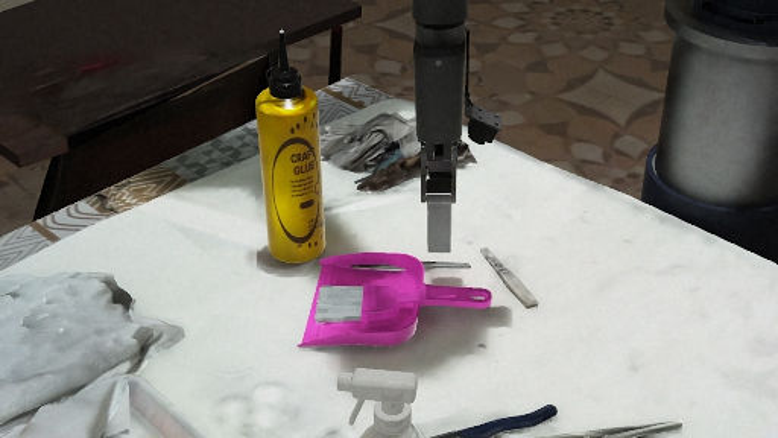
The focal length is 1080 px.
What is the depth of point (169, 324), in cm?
103.1
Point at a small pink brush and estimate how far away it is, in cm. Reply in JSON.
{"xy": [380, 301], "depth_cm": 104.4}
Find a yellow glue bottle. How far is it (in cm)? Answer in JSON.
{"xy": [289, 183], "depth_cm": 106.6}
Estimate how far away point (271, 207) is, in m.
1.092
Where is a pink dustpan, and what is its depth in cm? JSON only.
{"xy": [389, 330], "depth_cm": 103.0}
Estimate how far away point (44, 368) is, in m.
0.952
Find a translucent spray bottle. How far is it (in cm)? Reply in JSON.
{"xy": [395, 393], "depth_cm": 73.8}
